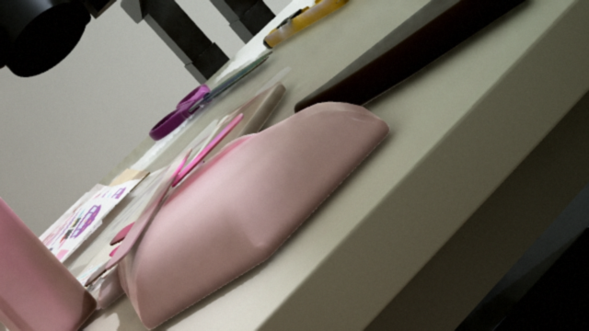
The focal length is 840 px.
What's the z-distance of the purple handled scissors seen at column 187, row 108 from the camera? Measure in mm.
767
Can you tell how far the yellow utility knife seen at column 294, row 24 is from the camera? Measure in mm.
699
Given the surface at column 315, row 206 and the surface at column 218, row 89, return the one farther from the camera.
surface at column 218, row 89
